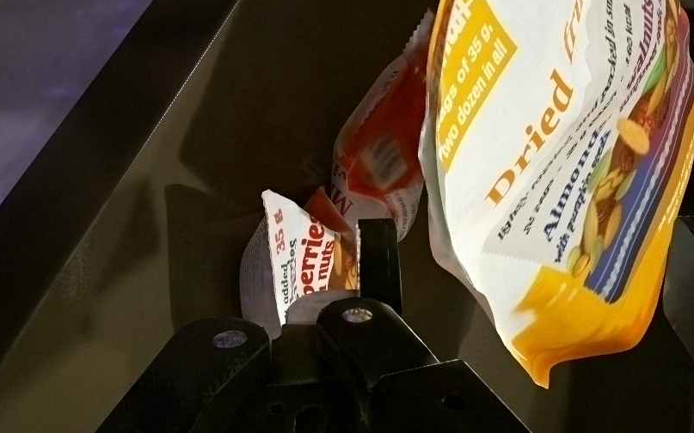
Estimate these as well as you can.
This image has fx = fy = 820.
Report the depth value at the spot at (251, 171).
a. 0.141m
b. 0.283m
b

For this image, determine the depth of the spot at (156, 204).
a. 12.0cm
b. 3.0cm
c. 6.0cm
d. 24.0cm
d

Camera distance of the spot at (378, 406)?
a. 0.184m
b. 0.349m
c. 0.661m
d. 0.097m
d

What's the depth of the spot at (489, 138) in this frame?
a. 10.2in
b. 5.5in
a

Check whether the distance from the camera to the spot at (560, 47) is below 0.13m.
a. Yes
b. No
b

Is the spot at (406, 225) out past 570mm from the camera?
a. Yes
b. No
b

